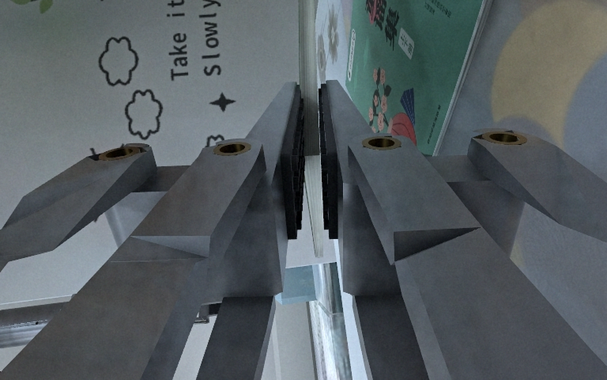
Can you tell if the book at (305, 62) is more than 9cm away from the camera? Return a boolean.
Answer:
True
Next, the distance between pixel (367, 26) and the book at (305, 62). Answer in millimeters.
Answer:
About 224mm.
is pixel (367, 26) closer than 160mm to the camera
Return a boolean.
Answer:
False
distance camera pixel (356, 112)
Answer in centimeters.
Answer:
Its depth is about 8.5cm.
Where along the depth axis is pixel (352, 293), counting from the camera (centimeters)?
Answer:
Its depth is about 6.0cm.
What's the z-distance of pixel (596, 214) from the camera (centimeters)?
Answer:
About 3.4cm from the camera.
